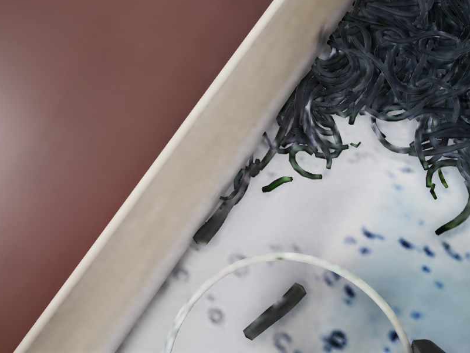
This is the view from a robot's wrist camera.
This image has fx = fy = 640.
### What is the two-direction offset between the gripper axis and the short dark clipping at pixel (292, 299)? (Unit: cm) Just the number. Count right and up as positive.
0.3, -1.5

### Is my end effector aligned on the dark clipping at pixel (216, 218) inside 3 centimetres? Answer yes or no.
yes

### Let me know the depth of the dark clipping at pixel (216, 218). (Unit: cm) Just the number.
16.2

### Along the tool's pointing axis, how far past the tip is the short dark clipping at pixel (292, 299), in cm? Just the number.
4.3

